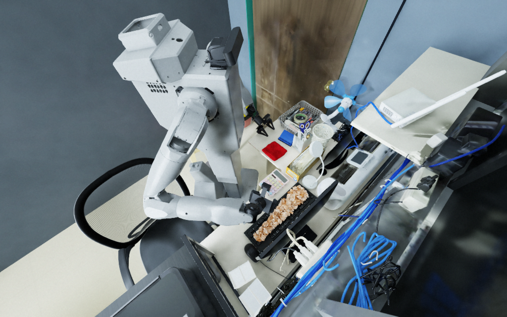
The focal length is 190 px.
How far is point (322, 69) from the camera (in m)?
1.398
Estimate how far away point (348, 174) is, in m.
1.095
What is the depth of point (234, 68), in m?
0.765
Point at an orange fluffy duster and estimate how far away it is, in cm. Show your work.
Location: (282, 210)
Edge pixels: (256, 240), (303, 188)
Size in the image = √((303 − 256)² + (240 − 188)²) = 70 px
True size ≈ 39.5 cm
Depth = focal length × true size ÷ size in the image = 190 × 39.5 ÷ 70 = 107.2 cm
